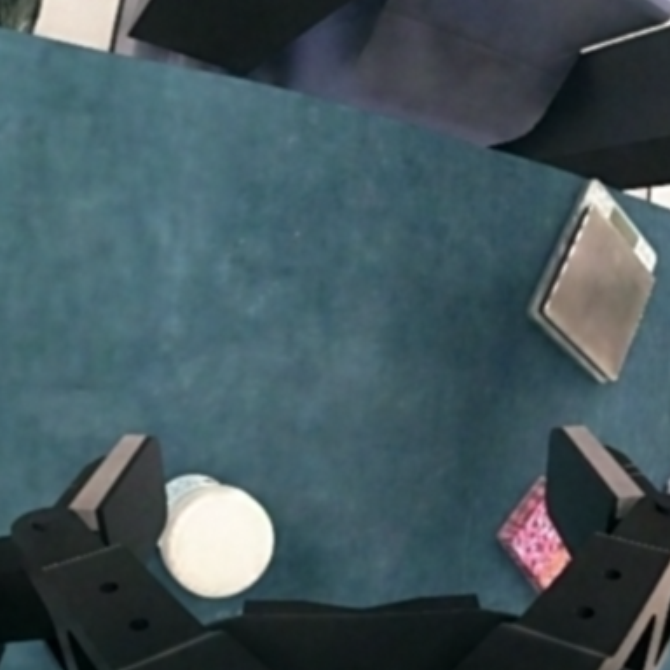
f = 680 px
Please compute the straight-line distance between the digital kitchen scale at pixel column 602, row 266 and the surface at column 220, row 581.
It comes to 13.9 inches.
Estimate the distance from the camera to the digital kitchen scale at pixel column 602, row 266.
Roughly 18.9 inches from the viewpoint.
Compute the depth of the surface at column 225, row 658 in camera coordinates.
Looks like 2.4 inches.
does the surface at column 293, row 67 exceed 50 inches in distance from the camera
No
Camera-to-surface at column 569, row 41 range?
Its depth is about 24.0 inches.
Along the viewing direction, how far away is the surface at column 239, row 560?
It's about 12.3 inches away.
